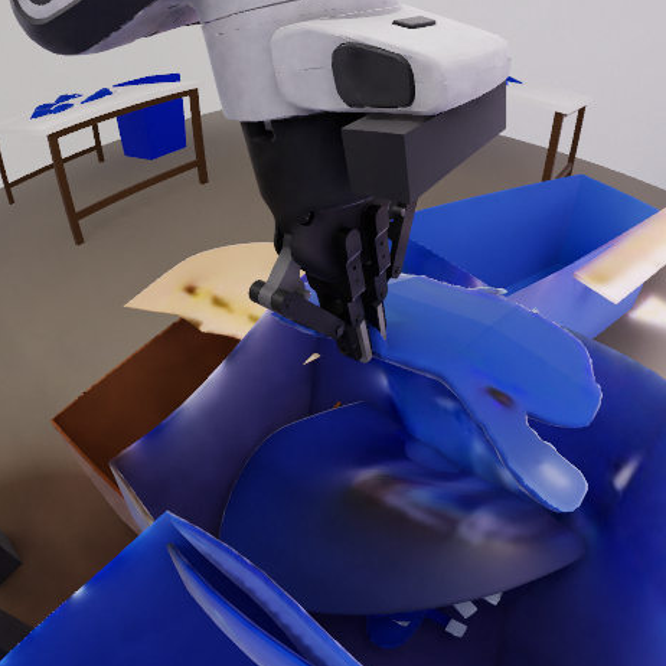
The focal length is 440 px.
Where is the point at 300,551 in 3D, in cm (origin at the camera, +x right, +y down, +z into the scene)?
(-5.3, 31.1, 57.9)

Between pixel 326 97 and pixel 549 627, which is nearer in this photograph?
pixel 326 97

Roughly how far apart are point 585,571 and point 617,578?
11.5 centimetres

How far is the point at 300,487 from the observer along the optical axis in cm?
65.6

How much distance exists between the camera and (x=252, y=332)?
60.0cm

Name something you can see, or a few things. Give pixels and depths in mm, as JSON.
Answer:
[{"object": "blue pouch", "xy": [495, 374], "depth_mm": 281}]

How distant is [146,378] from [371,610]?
793 mm

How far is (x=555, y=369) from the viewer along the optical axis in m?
0.302

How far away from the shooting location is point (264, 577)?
25.4 cm

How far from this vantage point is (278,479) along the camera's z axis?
0.681 meters

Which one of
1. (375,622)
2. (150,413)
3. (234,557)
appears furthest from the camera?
(150,413)

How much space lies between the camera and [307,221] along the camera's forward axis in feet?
0.680

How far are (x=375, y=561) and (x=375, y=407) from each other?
1.030ft

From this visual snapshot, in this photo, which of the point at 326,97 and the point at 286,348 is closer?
the point at 326,97

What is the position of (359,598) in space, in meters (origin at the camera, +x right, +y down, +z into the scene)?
(0.027, 0.357, 0.519)

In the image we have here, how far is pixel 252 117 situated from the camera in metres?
0.163

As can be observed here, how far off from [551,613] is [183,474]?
66.2 centimetres

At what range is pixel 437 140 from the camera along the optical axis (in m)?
0.140
